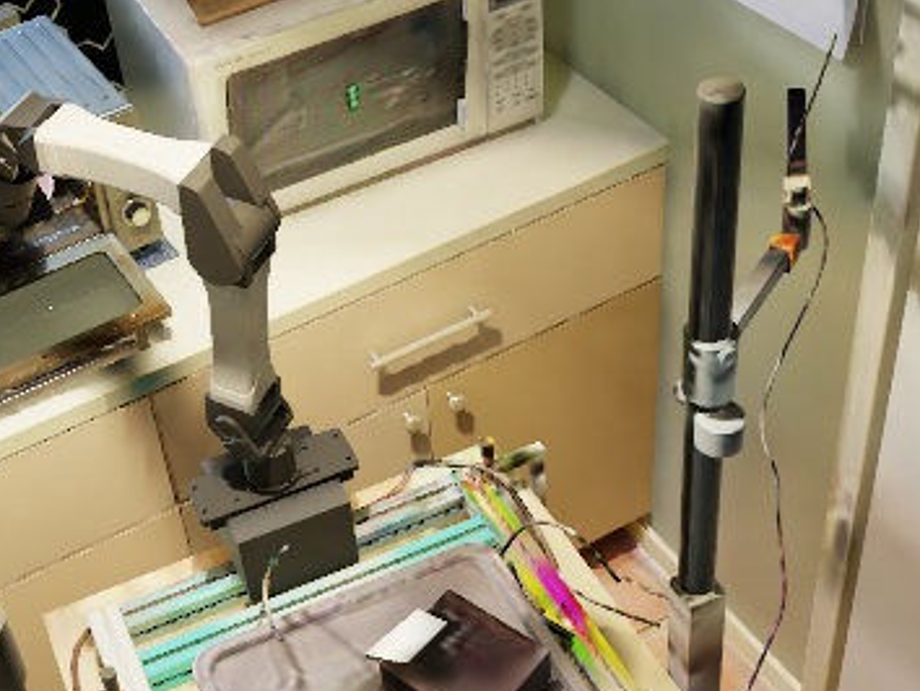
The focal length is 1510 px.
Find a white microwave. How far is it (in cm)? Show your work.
Pixel: (461, 9)
Endpoints: (125, 81), (543, 59)
Span in the image = √((543 - 125)² + (81 - 59)²) = 419 px
Real span ≈ 61.7 cm
Distance = focal length × real span / span in the image = 1510 × 61.7 / 419 = 222.4 cm
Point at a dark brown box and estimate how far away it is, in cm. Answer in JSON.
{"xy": [456, 679], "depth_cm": 143.0}
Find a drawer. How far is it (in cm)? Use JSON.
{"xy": [378, 367], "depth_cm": 211.3}
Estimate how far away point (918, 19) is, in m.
1.625
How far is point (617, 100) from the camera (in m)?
2.279
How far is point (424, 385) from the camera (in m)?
2.229
